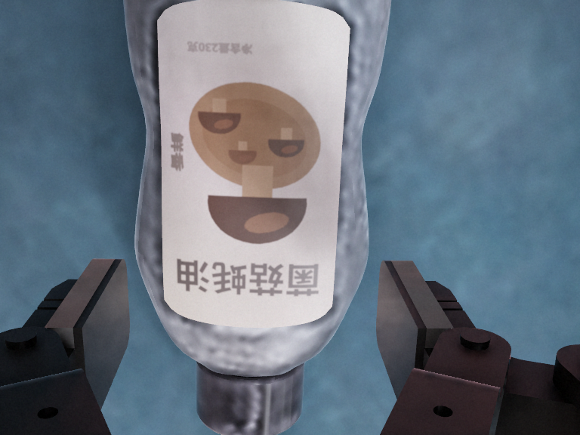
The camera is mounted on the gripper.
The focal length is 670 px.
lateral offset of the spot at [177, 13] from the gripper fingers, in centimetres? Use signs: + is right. -1.8
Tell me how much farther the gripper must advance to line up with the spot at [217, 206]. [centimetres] 2.5
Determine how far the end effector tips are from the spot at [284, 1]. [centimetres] 7.1
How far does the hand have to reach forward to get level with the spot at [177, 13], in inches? 1.0
